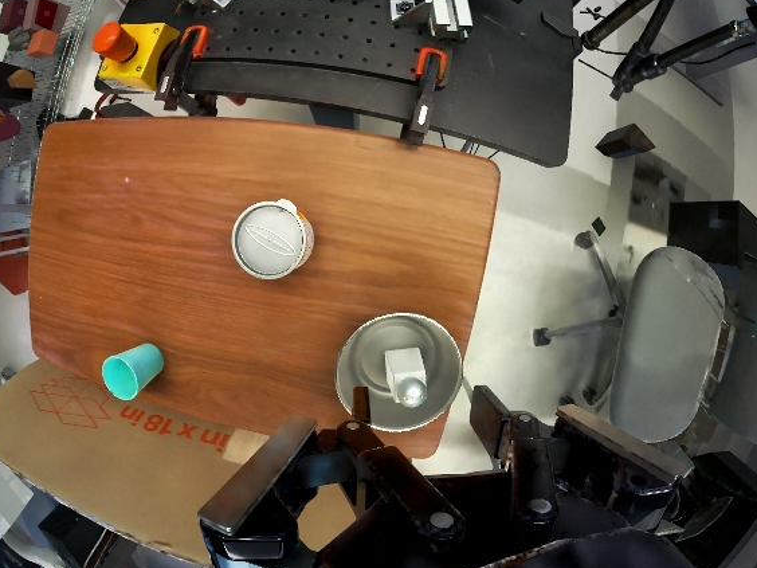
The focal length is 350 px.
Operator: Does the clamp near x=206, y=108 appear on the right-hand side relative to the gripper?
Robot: No
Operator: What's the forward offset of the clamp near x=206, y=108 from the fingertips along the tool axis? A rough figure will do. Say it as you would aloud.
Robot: Twenty-three centimetres
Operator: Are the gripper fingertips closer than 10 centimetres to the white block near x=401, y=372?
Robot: No
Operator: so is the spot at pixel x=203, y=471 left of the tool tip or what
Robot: Yes
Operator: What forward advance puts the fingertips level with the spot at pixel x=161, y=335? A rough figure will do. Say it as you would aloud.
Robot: Nineteen centimetres
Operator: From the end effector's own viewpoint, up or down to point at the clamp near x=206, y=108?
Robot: Up
